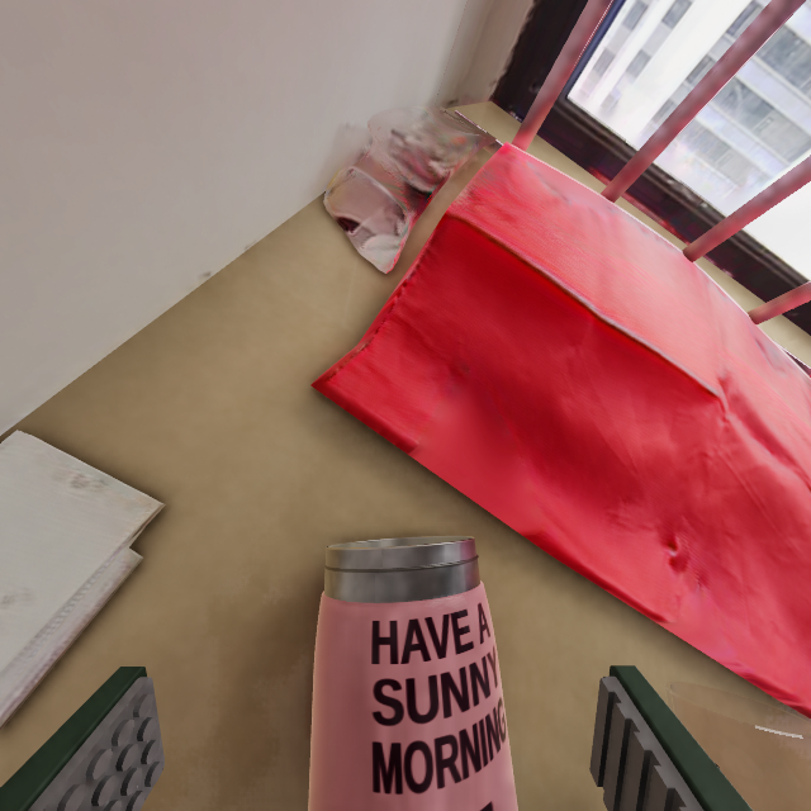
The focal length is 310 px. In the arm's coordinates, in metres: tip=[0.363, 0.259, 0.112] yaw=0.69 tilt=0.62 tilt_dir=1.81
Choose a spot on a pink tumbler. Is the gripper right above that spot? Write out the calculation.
Pink tumbler: pixel (393, 715)
Where the gripper would land: (349, 606)
Gap right in the image ≈ 0.015 m
Gap up in the image ≈ -0.031 m
Image right, in the arm's axes = (cos(yaw), sin(yaw)) = (cos(0.69), sin(0.69)) = (0.771, 0.637)
Image up, in the arm's axes = (-sin(yaw), cos(yaw)) = (-0.637, 0.771)
Move = gap right × image right + gap up × image up = 0.015 × (0.771, 0.637) + (-0.031) × (-0.637, 0.771) = (0.031, -0.014) m
Target = tip + move = (0.363, 0.259) + (0.031, -0.014) = (0.394, 0.245) m
Distance to move = √(0.031² + (-0.014)²) = 0.034 m
Lined up (within 0.02 m)? 0.034 ≥ 0.02, so no
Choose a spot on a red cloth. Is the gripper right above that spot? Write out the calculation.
Red cloth: pixel (568, 304)
Where the gripper would land: (349, 606)
Gap right in the image ≈ 0.177 m
Gap up in the image ≈ 0.212 m
Image right, in the arm's axes = (cos(yaw), sin(yaw)) = (cos(0.69), sin(0.69)) = (0.771, 0.637)
Image up, in the arm's axes = (-sin(yaw), cos(yaw)) = (-0.637, 0.771)
Move = gap right × image right + gap up × image up = 0.177 × (0.771, 0.637) + 0.212 × (-0.637, 0.771) = (0.001, 0.276) m
Target = tip + move = (0.363, 0.259) + (0.001, 0.276) = (0.364, 0.535) m
Distance to move = √(0.001² + 0.276²) = 0.276 m
Lined up (within 0.02 m)? 0.276 ≥ 0.02, so no
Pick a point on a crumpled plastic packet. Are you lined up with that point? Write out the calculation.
Crumpled plastic packet: pixel (399, 190)
Where the gripper would land: (349, 606)
Gap right in the image ≈ 0.034 m
Gap up in the image ≈ 0.356 m
Image right, in the arm's axes = (cos(yaw), sin(yaw)) = (cos(0.69), sin(0.69)) = (0.771, 0.637)
Image up, in the arm's axes = (-sin(yaw), cos(yaw)) = (-0.637, 0.771)
Move = gap right × image right + gap up × image up = 0.034 × (0.771, 0.637) + 0.356 × (-0.637, 0.771) = (-0.201, 0.296) m
Target = tip + move = (0.363, 0.259) + (-0.201, 0.296) = (0.162, 0.555) m
Distance to move = √((-0.201)² + 0.296²) = 0.358 m
Lined up (within 0.02 m)? 0.358 ≥ 0.02, so no
